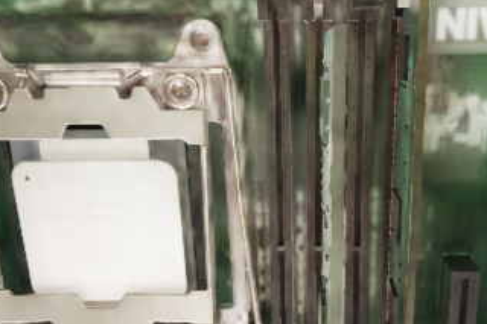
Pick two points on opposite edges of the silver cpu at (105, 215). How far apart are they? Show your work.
Physical size ≈ 4.4 cm
Edges: (19, 223), (191, 209)
Size in the image = √((191 − 19)² + (223 − 209)²) = 173 px
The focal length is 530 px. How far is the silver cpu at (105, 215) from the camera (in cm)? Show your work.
Distance from the camera = focal length × physical size ÷ size in the image = 530 × 4.4 ÷ 173 = 13.5 cm
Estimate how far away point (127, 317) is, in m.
0.141
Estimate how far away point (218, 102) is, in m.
0.134
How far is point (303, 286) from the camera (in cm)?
15.0
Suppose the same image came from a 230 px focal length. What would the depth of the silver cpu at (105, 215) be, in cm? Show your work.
Distance from the camera = focal length × physical size ÷ size in the image = 230 × 4.4 ÷ 173 = 5.8 cm
